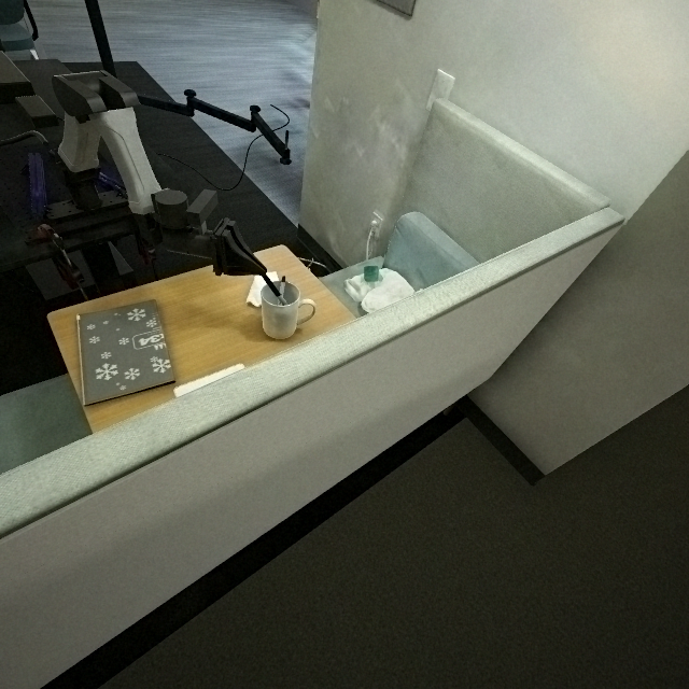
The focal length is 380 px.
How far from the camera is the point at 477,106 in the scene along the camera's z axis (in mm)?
1234

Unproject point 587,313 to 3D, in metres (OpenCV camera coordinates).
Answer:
(0.763, -0.096, 1.207)

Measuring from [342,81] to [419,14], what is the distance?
0.462 meters

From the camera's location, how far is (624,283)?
109.2cm

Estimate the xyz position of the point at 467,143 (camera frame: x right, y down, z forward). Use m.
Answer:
(0.393, -0.640, 1.223)

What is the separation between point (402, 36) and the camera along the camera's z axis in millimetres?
1352

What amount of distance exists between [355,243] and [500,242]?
2.945 ft

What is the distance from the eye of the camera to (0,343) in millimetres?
1646

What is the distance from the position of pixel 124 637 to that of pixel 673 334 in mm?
1782

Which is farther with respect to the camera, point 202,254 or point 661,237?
point 661,237

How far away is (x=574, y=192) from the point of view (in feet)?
3.389

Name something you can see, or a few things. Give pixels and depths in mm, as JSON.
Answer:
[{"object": "white mug", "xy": [272, 322], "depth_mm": 900}, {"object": "gray snowflake-patterned slab", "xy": [125, 347], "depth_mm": 860}]

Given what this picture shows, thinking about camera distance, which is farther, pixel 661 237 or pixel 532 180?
pixel 532 180

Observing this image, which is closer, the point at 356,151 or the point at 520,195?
the point at 520,195

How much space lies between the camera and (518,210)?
1.175 meters

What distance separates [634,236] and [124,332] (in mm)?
1321

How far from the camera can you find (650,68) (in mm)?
884

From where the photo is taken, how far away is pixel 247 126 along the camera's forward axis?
1.193 m
